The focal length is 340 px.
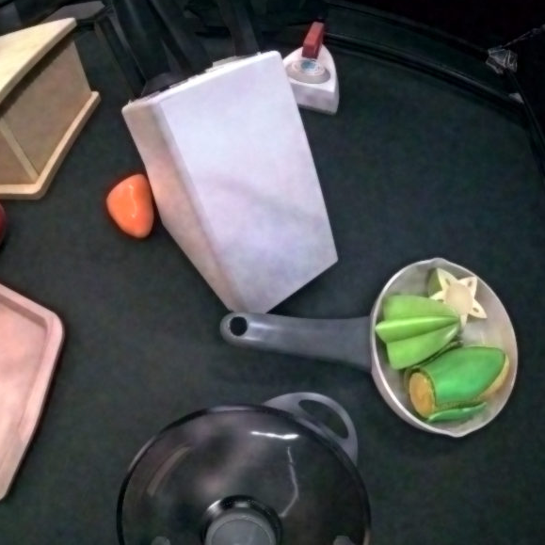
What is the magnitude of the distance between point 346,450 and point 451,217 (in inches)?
9.07

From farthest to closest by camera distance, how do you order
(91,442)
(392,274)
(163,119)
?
(392,274), (91,442), (163,119)

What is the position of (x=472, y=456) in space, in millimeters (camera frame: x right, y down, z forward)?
(145, 127, 193)

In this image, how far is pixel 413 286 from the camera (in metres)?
0.238

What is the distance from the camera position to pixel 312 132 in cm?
31.6

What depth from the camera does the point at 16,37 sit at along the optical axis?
22.2cm

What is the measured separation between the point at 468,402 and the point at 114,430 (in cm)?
22.3

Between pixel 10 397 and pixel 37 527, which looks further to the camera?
pixel 10 397

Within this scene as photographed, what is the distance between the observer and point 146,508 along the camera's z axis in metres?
0.113

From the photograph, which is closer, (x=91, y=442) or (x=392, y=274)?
(x=91, y=442)

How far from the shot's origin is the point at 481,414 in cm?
18.8

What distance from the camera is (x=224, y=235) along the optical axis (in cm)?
17.0

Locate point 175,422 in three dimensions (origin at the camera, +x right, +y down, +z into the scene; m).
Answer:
(-0.043, 0.066, 0.138)

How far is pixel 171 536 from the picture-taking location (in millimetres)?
108

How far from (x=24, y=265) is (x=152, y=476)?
213 mm

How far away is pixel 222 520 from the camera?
10.1 cm

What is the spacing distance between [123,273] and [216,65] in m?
0.157
